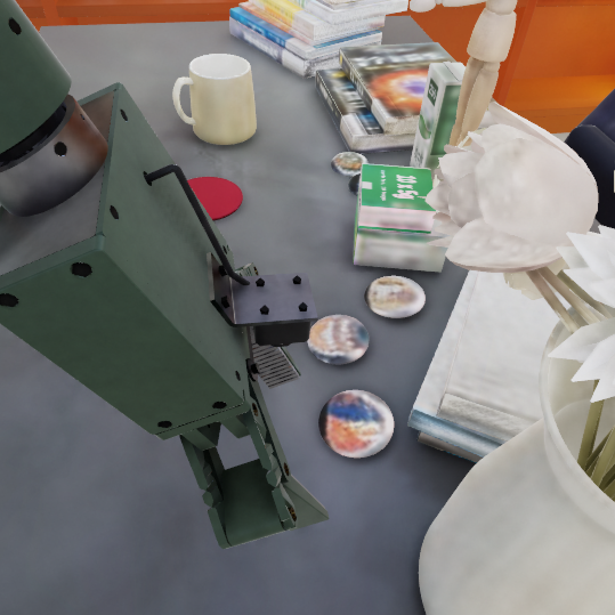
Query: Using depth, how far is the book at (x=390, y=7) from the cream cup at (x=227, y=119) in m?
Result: About 0.396m
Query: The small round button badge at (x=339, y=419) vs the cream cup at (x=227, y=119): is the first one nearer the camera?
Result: Yes
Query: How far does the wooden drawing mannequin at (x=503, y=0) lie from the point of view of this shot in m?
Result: About 0.477m
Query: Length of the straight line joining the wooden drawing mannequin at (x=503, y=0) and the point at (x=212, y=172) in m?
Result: About 0.375m
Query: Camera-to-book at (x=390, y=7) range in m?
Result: About 0.901m
